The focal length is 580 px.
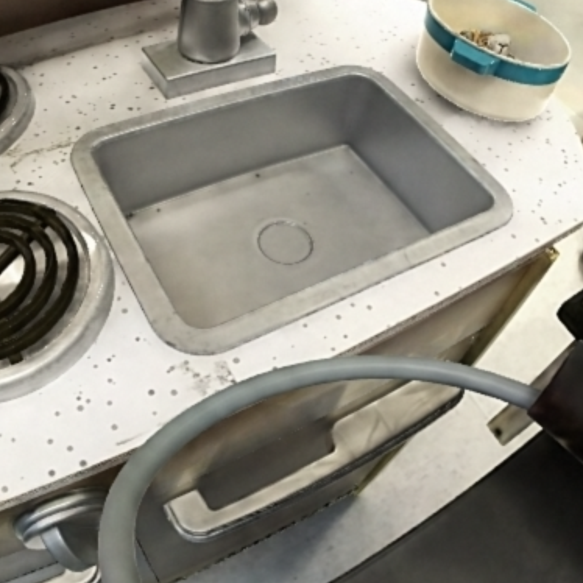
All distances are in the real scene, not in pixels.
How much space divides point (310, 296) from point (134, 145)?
16.7 cm

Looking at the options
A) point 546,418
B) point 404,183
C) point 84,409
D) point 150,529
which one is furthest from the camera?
point 404,183

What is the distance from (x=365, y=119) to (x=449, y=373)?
378 mm

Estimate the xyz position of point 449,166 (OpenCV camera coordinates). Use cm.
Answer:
(11.4, -8.8, 39.7)

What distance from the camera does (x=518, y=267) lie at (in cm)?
35.7

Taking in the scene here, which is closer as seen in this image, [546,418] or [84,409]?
[546,418]

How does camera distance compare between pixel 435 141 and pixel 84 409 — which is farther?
pixel 435 141

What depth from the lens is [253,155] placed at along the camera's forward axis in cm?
43.8

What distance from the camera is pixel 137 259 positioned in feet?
0.989

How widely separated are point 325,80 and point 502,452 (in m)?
0.701

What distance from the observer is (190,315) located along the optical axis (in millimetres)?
366

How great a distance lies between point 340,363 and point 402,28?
18.72 inches

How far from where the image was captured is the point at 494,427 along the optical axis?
0.348 m

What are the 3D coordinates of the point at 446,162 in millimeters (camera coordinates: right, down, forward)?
(112, -90, 399)

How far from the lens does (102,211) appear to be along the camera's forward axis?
0.318 m

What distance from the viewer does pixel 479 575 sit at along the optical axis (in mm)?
101

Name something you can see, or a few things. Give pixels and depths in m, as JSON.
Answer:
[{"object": "white bowl", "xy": [445, 61], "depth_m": 0.408}, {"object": "sink", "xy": [247, 217], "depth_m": 0.421}]

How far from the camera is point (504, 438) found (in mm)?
343
